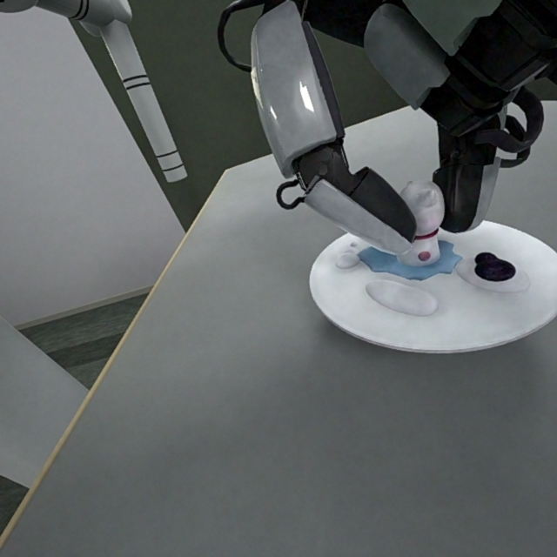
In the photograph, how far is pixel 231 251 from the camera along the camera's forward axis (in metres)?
0.320

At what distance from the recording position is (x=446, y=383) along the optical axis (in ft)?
0.414

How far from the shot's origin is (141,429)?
15.7cm

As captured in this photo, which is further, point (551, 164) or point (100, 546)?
point (551, 164)

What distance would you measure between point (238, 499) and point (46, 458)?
60.7cm

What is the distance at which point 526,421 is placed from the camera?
10.5cm

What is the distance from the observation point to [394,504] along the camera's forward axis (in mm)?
98

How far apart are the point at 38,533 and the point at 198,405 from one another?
0.087 m

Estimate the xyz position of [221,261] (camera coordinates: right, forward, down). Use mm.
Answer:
(-65, 308, -19)

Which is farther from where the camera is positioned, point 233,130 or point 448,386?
point 233,130

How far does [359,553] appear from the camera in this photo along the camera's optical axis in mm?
91

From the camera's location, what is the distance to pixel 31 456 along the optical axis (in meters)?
0.477

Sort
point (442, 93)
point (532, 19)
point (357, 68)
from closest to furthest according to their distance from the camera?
point (532, 19) < point (442, 93) < point (357, 68)

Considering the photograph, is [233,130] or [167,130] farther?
[233,130]

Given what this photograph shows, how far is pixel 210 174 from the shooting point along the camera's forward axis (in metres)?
1.041

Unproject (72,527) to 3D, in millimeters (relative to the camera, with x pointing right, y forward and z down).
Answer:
(-96, 125, 116)

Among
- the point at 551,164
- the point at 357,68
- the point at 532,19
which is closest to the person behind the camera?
the point at 532,19

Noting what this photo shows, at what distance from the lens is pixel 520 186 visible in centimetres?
24.3

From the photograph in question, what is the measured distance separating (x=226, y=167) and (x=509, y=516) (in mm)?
1102

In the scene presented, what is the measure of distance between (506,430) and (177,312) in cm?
23.3

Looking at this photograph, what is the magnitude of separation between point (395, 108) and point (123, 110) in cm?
94.1

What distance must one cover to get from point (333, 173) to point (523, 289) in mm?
84

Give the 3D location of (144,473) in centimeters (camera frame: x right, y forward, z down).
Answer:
(-6.8, 13.6, 9.8)
